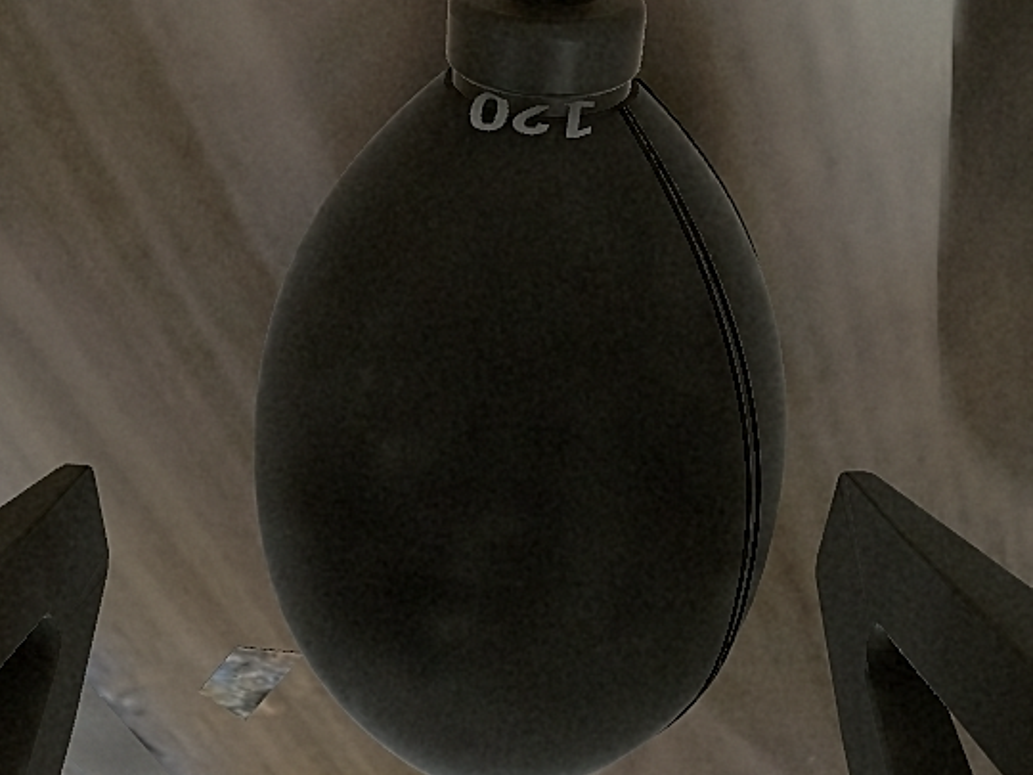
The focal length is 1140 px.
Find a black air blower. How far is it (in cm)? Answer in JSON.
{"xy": [551, 406], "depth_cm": 8.7}
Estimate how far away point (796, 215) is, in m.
0.130
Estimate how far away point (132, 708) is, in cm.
19.7
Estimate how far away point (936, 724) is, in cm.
9.9
